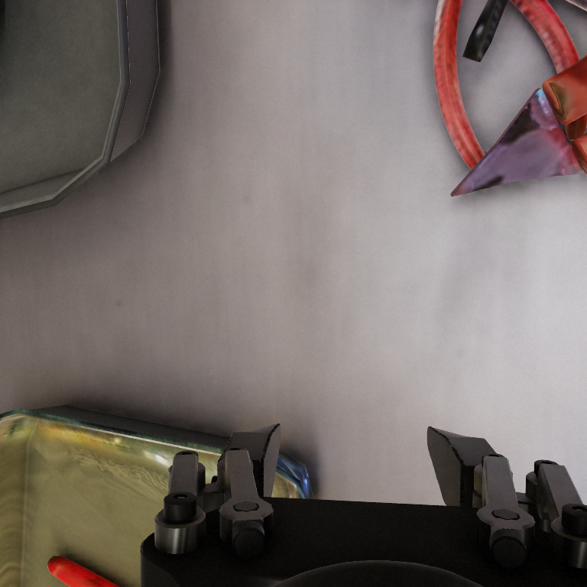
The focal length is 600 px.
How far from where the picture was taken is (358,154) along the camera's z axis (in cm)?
27.4

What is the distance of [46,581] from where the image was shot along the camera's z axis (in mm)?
361

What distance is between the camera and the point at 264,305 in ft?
0.977

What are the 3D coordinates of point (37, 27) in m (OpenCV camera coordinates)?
(-0.134, -0.140, 0.318)

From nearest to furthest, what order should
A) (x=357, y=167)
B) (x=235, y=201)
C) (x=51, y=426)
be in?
(x=357, y=167) < (x=235, y=201) < (x=51, y=426)

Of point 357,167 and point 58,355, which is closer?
point 357,167

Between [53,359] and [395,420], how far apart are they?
196 mm

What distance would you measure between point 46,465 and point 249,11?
10.64 inches

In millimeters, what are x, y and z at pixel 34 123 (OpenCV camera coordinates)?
(-140, -92, 326)

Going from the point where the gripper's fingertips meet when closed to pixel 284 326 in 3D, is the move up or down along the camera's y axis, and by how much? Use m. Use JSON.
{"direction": "up", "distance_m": 0.038}

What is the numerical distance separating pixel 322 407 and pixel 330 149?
0.403 ft

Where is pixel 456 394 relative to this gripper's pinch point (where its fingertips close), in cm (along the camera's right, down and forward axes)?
(5.0, -0.8, 3.9)

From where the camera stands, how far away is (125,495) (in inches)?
13.16

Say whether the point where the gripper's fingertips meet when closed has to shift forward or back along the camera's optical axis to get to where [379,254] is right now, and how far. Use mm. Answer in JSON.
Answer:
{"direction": "forward", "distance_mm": 43}

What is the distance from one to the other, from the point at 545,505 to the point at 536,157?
0.137m

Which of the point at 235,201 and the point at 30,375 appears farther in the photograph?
the point at 30,375

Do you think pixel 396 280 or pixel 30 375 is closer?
pixel 396 280

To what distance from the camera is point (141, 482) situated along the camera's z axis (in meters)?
0.330

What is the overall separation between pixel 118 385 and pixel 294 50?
0.196m

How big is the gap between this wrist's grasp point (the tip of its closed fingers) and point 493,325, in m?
0.081

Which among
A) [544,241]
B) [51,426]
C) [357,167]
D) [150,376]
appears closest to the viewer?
[544,241]

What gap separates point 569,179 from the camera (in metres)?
0.247

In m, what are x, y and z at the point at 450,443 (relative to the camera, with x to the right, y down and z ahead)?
(0.049, 0.047, 0.190)

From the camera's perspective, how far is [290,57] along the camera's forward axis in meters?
0.279

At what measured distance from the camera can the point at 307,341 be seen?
29.3 cm

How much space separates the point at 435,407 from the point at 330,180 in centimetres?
11.5

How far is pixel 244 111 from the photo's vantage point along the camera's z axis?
289mm
